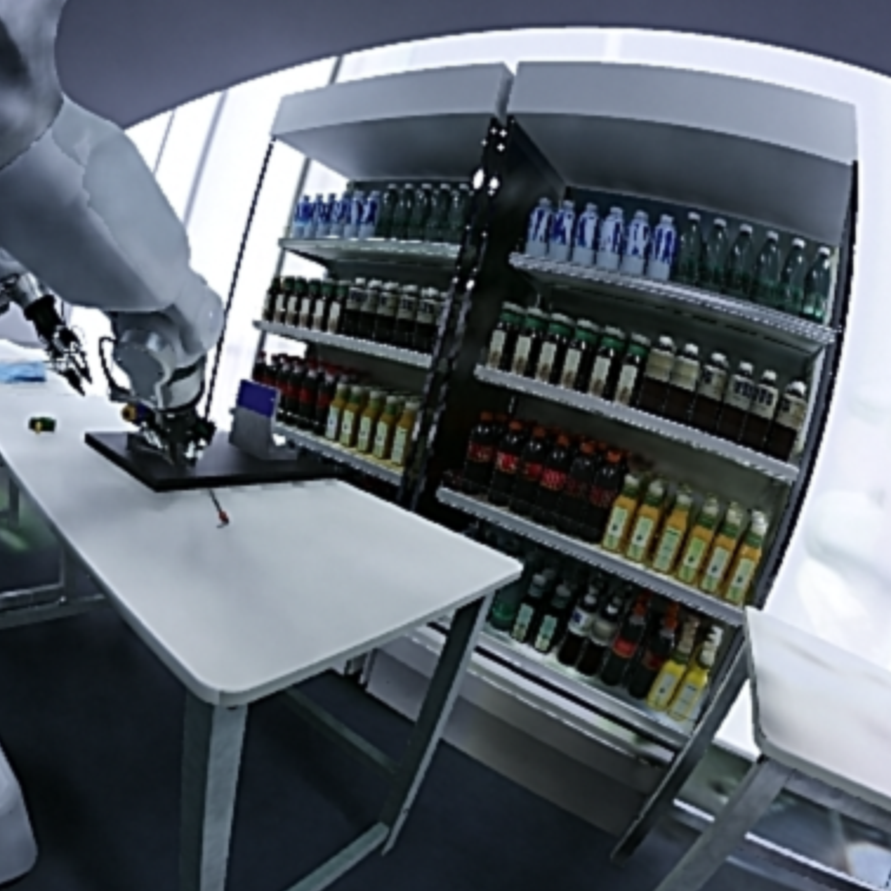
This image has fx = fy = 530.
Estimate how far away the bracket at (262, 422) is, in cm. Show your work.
True span: about 14.0 cm
Edges: (262, 384), (262, 459)
Span in pixels = 459 - 384 = 75 px
Distance = focal length * true span / span in pixels = 530 * 14.0 / 75 = 98.9 cm
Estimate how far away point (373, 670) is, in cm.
157.1
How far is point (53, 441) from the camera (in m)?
0.83
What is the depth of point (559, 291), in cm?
158.2
